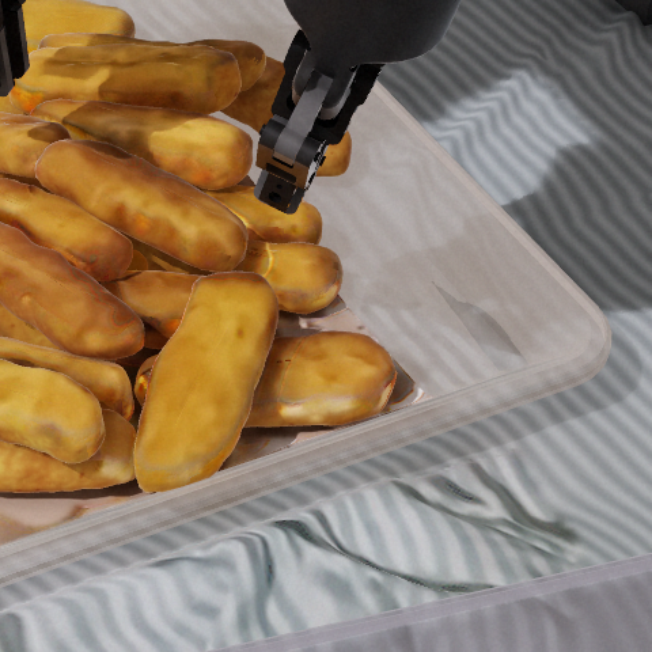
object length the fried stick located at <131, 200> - 11.0 centimetres
